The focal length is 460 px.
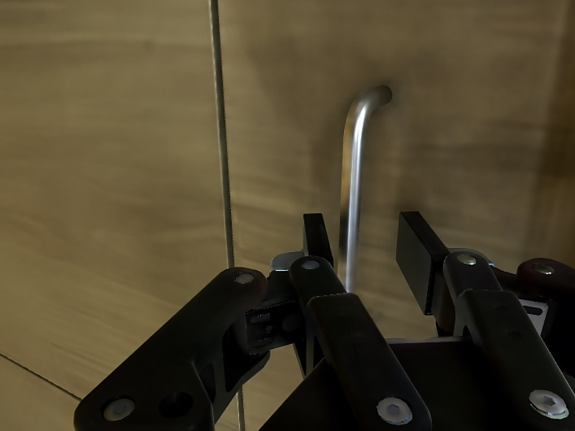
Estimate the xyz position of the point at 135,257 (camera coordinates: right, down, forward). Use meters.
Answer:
(-0.094, 0.026, 0.284)

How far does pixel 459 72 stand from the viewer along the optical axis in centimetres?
15.6

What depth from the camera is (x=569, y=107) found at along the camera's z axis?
0.143 meters

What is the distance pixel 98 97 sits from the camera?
25.2 centimetres

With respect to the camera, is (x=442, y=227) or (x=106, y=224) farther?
(x=106, y=224)

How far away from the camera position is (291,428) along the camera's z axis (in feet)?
0.257

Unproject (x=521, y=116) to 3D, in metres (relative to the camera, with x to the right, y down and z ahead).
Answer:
(0.078, -0.033, 0.151)

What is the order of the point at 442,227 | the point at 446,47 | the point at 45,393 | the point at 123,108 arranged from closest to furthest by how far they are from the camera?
1. the point at 446,47
2. the point at 442,227
3. the point at 123,108
4. the point at 45,393

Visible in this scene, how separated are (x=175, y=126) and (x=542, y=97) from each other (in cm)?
16.2

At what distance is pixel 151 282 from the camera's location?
28.5 centimetres

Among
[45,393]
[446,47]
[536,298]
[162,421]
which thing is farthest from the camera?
[45,393]

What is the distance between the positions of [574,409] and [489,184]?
0.340 feet

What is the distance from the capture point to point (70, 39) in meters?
0.248

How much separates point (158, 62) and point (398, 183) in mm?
130

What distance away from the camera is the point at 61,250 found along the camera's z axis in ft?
1.069

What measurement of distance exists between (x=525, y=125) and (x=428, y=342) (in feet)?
0.301

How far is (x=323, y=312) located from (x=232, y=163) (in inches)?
5.32

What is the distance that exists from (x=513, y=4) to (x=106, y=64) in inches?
7.57

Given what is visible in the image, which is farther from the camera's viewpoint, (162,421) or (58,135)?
(58,135)

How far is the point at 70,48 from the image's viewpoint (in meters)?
0.251

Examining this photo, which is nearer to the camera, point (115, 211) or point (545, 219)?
point (545, 219)

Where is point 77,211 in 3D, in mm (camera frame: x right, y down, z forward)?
(-136, -3, 299)

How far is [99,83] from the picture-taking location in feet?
0.814
